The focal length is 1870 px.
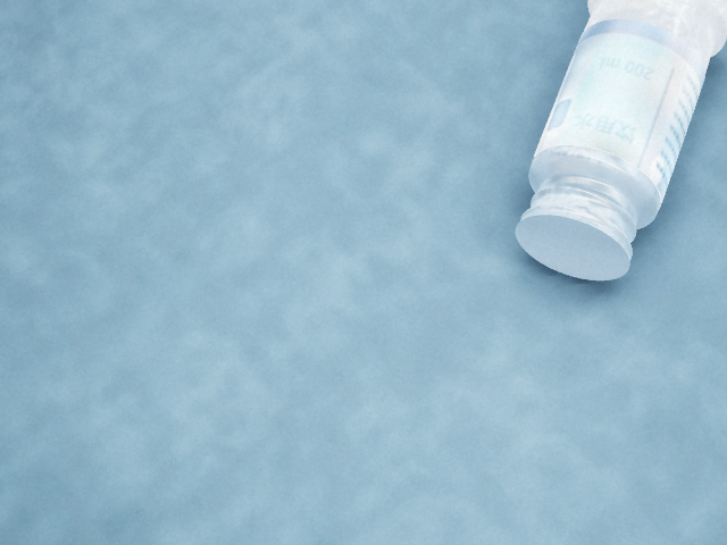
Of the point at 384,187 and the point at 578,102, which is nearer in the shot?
the point at 578,102

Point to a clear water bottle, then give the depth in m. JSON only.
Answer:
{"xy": [656, 92], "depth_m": 0.694}

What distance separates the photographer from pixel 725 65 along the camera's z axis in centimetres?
75.5

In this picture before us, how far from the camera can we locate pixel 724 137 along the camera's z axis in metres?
0.74

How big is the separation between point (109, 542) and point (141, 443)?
0.131 feet

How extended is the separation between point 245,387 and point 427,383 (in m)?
0.07

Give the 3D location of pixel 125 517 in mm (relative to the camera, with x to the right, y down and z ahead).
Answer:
(-88, 90, 689)

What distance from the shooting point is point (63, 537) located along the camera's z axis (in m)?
0.69

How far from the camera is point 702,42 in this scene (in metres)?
0.71

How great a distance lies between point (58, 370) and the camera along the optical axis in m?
0.72

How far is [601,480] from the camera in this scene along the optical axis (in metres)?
0.68

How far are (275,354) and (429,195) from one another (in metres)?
0.09

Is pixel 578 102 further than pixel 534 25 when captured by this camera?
No

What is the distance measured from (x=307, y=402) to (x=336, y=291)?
0.05 metres

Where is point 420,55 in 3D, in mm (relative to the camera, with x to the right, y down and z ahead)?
(24, -90, 772)

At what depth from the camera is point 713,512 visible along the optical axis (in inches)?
26.27

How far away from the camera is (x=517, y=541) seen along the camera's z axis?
0.67m
